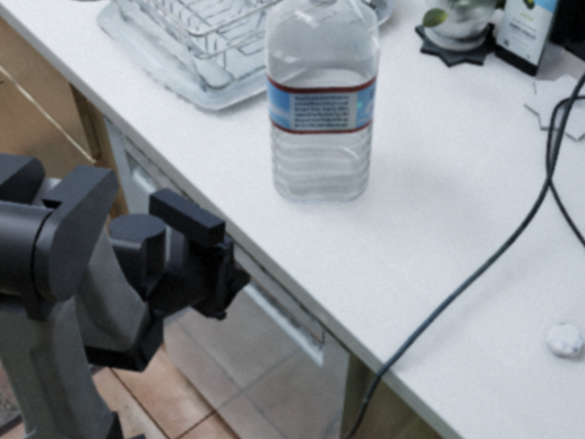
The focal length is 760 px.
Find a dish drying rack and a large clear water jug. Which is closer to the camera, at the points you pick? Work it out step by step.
Dish drying rack: at (262, 7), depth ≈ 106.9 cm
Large clear water jug: at (322, 61), depth ≈ 84.8 cm
Depths: 84.8 < 106.9
Closer: large clear water jug
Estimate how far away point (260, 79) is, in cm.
116.5
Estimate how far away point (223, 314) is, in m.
0.90
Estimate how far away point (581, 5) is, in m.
1.19
